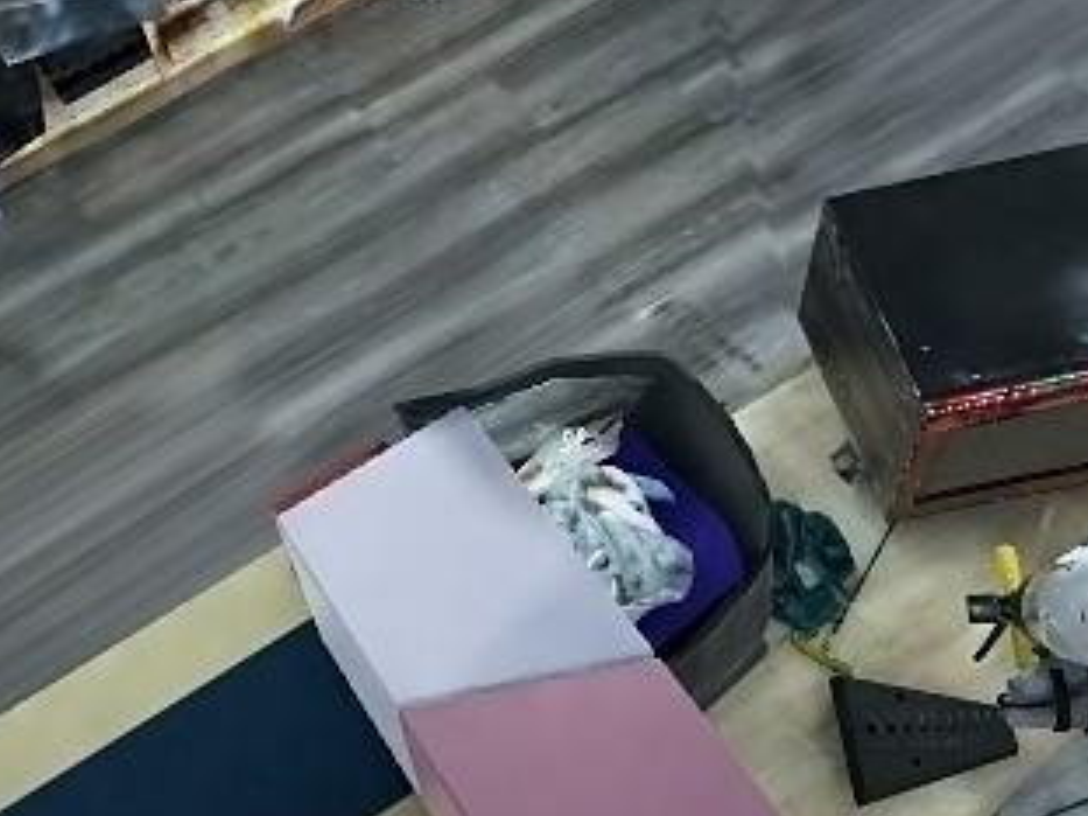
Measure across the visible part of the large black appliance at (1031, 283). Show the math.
Real span ~ 42.0 cm
Endpoints: (1005, 157), (1075, 486)
Span in pixels = sqrt((1075 - 1005)**2 + (486 - 157)**2) = 336 px
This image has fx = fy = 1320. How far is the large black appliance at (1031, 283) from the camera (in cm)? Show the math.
Distance = focal length * real span / span in pixels = 1320 * 42.0 / 336 = 165.0 cm
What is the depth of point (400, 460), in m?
1.17
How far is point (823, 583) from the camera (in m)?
1.64
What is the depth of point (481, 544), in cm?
111.4
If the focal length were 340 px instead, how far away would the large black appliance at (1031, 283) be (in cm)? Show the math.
Distance = focal length * real span / span in pixels = 340 * 42.0 / 336 = 42.5 cm
